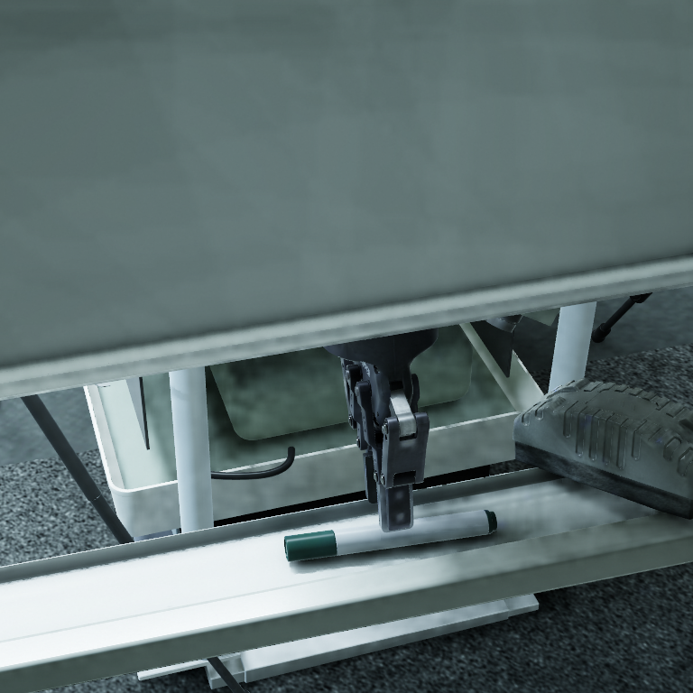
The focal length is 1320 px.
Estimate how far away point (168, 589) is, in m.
0.872
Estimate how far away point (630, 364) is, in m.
2.081
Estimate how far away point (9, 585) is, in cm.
88.1
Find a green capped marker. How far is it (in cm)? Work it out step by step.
Pixel: (365, 534)
Edges: (336, 542), (497, 520)
Span in pixels = sqrt((497 - 336)^2 + (542 - 520)^2) = 162 px
Real span ≈ 11.0 cm
Depth = focal length * real span / span in pixels = 1320 * 11.0 / 162 = 89.6 cm
